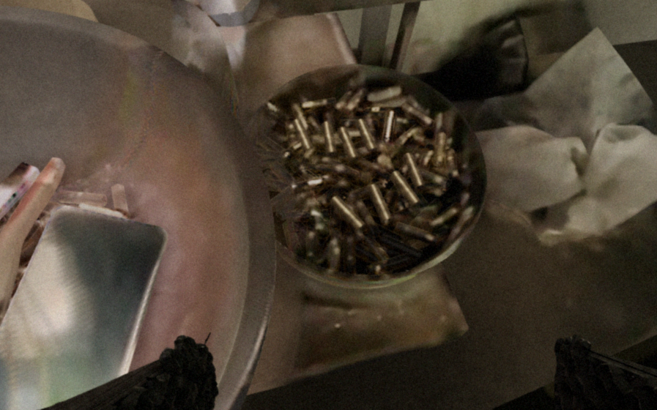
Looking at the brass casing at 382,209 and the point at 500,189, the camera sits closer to the brass casing at 382,209.
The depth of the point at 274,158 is 37.3 centimeters.
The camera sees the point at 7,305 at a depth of 27.4 centimeters.
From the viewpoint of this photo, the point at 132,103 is 33.5 centimeters away.
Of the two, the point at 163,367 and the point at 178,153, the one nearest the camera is the point at 163,367.
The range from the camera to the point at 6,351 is 25.7 centimeters.
